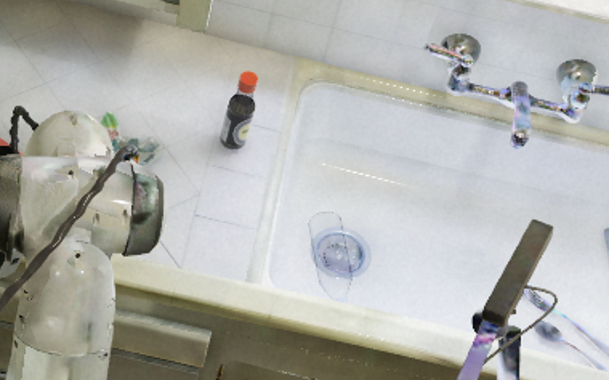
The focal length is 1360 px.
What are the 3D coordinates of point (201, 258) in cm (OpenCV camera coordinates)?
(-16.6, 11.1, 218.1)

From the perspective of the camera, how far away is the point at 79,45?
94.17 inches

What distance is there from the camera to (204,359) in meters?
2.279

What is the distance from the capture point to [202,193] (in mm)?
2256

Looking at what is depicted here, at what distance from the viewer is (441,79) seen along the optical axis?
2463 millimetres

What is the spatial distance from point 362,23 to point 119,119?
45.6 cm

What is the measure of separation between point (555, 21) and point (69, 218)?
45.57 inches

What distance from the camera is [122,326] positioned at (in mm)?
2228

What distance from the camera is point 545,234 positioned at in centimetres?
183.0

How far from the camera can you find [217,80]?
7.887 ft

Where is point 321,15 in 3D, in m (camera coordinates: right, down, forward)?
(0.029, -0.305, 2.381)

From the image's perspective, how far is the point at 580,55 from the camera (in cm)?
236.5

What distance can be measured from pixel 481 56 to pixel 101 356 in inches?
44.76

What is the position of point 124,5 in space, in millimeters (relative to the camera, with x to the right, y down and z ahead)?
(-325, -332, 2438)

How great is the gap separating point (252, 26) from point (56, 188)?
3.276 ft

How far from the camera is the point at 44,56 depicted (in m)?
2.362
